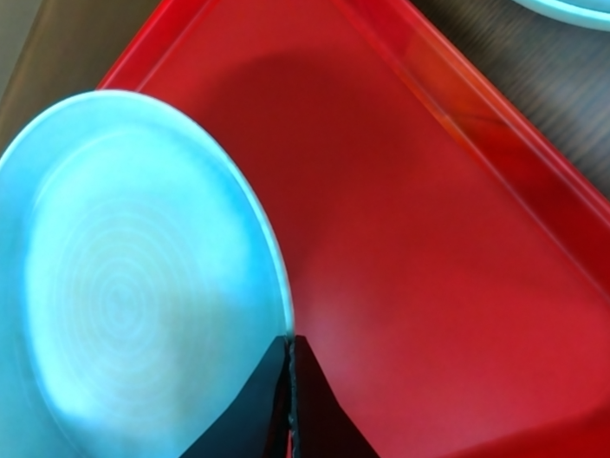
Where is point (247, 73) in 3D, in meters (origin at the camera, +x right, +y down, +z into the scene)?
(-0.036, -0.094, 0.166)

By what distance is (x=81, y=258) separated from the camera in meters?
0.14

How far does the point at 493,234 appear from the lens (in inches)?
5.25

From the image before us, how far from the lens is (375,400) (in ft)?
0.51

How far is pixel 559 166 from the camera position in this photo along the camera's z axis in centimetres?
11.1

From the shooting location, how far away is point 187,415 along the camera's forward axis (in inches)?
4.85

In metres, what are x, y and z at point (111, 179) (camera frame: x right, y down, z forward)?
(-0.094, -0.025, 0.132)

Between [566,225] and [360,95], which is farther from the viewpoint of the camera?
[360,95]

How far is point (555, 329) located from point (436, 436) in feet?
0.22

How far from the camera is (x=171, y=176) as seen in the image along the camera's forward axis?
121mm

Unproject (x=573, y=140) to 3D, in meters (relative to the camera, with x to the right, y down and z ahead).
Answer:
(0.103, -0.036, 0.125)

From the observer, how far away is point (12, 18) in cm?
22.9

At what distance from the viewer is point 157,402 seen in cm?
12.8

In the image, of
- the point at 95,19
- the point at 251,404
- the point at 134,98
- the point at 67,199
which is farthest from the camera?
the point at 95,19

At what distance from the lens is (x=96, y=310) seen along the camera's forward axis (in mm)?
138

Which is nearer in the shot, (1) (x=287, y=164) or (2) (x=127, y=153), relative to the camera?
(2) (x=127, y=153)

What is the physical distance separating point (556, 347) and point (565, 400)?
0.065 ft

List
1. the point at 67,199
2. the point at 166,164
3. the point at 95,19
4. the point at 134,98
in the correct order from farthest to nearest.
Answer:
the point at 95,19
the point at 67,199
the point at 166,164
the point at 134,98

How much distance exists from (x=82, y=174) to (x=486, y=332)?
0.656 feet

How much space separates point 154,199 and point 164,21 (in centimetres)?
13.0

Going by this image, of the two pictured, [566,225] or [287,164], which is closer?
[566,225]

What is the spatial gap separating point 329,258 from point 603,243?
0.329ft

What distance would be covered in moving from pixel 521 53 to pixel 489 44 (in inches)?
0.50
